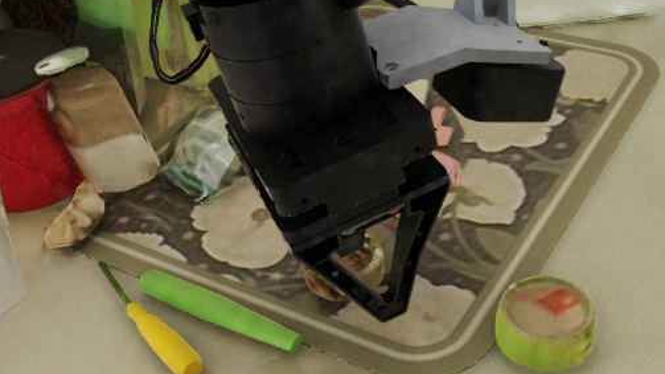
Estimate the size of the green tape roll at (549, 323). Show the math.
Physical span ≈ 5.0 cm
Edge pixels: (495, 323), (595, 323)
Apparent span = 595 − 495 = 100 px
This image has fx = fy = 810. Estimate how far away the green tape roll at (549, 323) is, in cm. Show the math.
Depth = focal length × physical span / apparent span = 810 × 5.0 / 100 = 40.5 cm
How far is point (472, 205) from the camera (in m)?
0.518
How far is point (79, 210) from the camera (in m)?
0.507
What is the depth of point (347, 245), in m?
0.400
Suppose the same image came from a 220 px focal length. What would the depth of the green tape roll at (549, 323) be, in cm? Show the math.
Depth = focal length × physical span / apparent span = 220 × 5.0 / 100 = 11.0 cm
